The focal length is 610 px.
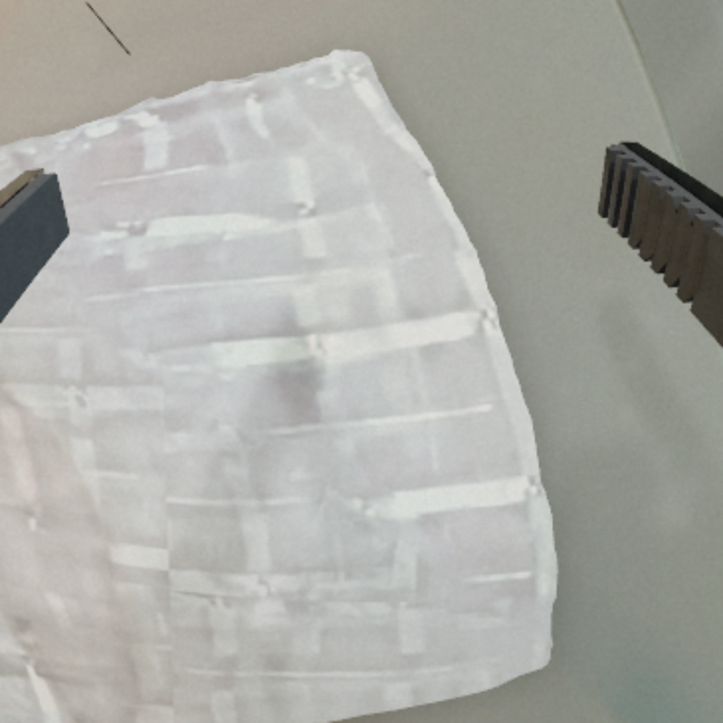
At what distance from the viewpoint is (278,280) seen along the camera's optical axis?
0.606ft

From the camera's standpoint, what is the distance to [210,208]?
189mm

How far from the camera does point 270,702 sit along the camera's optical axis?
161mm

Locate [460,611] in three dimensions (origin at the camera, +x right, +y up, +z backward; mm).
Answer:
(29, -73, -166)

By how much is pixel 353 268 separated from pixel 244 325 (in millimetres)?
38

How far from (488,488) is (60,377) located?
0.14 metres

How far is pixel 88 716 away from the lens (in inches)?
6.23

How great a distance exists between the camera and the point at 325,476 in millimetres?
174

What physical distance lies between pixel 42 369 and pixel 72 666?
0.318 feet

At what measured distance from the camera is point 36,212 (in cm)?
8.1

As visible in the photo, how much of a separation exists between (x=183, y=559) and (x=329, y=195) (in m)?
0.12

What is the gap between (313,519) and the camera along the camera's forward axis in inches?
6.75

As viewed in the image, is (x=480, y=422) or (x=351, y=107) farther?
(x=351, y=107)

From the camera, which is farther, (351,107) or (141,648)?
(351,107)

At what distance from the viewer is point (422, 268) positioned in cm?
18.5

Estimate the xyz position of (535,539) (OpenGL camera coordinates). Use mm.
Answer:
(51, -53, -170)

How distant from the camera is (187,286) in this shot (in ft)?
0.60

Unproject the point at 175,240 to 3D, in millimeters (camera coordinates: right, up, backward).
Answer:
(-60, 38, -187)

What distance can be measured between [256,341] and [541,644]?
0.412 feet

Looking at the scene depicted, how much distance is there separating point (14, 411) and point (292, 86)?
0.483ft
